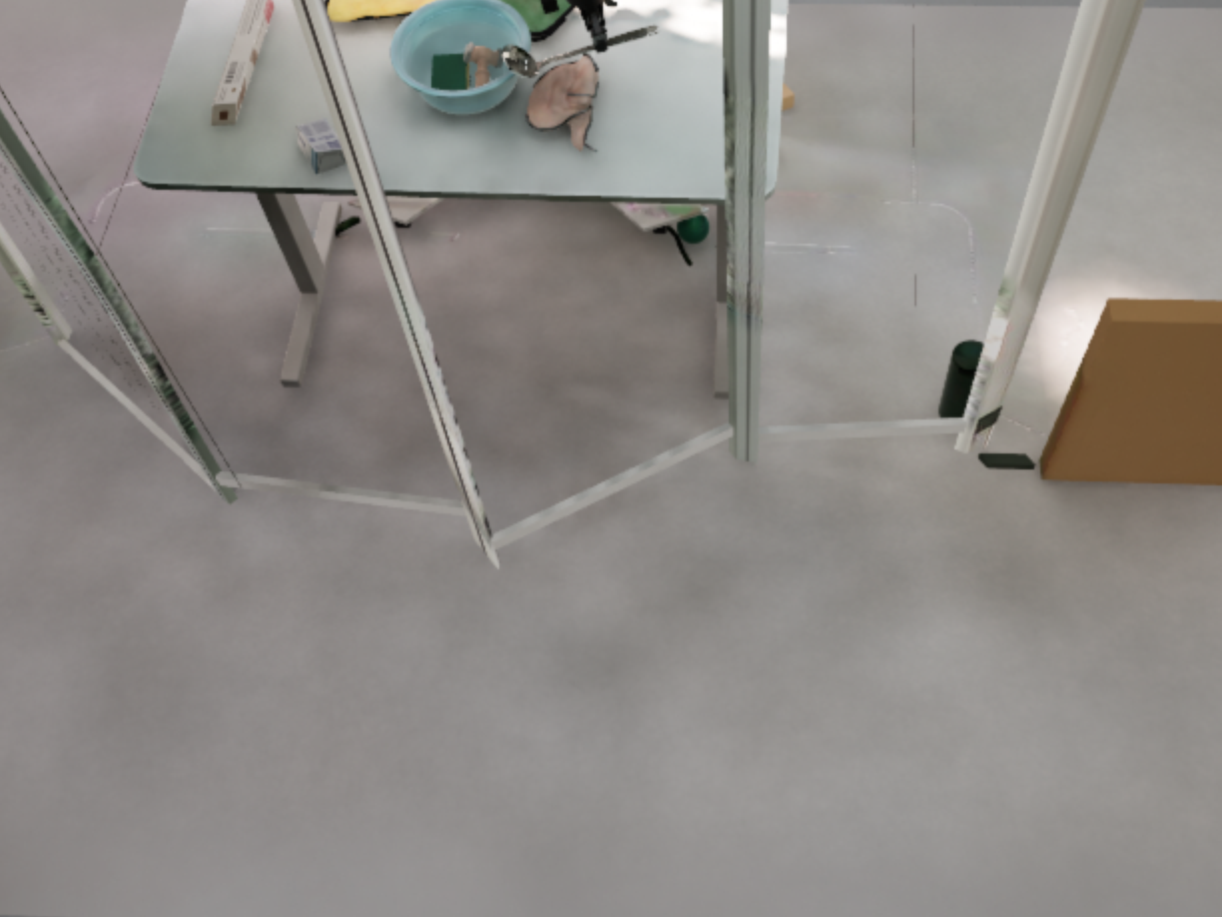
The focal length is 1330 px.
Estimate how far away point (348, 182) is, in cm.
239.5
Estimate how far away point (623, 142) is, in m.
2.42
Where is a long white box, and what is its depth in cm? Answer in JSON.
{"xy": [256, 18], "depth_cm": 256.2}
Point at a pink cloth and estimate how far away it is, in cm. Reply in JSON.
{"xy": [568, 98], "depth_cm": 245.2}
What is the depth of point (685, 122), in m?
2.45
